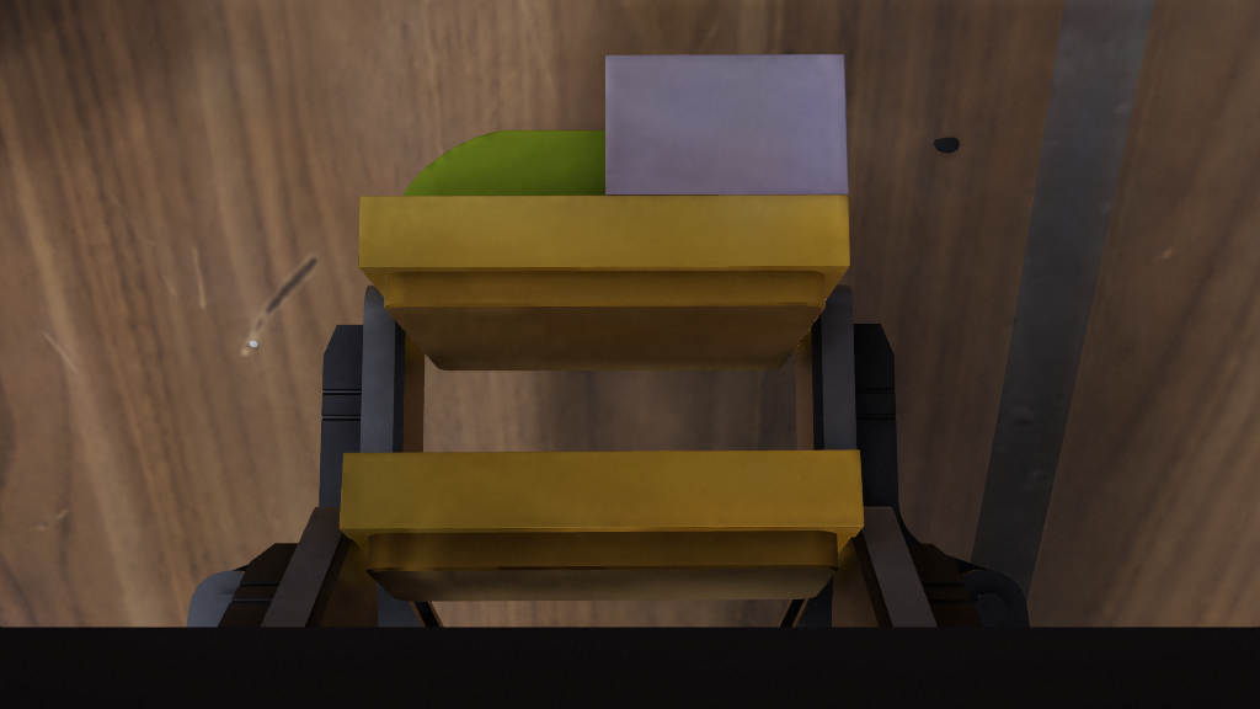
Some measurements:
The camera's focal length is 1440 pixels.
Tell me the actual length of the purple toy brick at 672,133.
Measured along its longest side, the purple toy brick at 672,133 is about 3.2 cm.
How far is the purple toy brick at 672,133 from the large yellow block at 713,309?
The actual distance between the purple toy brick at 672,133 and the large yellow block at 713,309 is close to 2.4 cm.
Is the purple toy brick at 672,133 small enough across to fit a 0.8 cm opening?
no
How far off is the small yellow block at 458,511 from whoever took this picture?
From where the picture was taken, the small yellow block at 458,511 is about 17.6 cm away.
